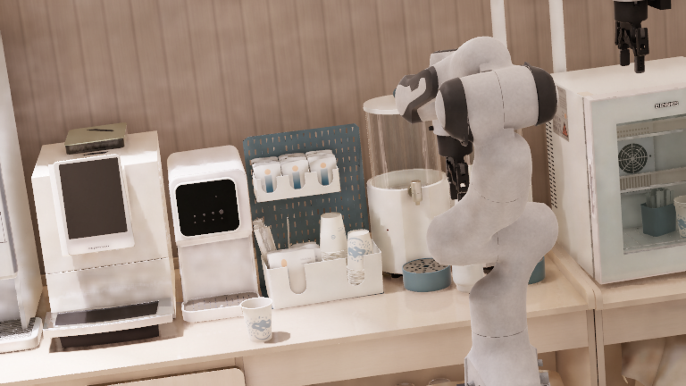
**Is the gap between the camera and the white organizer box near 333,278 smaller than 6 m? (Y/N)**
Y

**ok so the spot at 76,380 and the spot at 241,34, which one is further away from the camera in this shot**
The spot at 241,34

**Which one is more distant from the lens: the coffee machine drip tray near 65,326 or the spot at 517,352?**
The coffee machine drip tray near 65,326

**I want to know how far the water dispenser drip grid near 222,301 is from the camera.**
3.55 m

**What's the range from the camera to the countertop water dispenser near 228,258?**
3.59 m

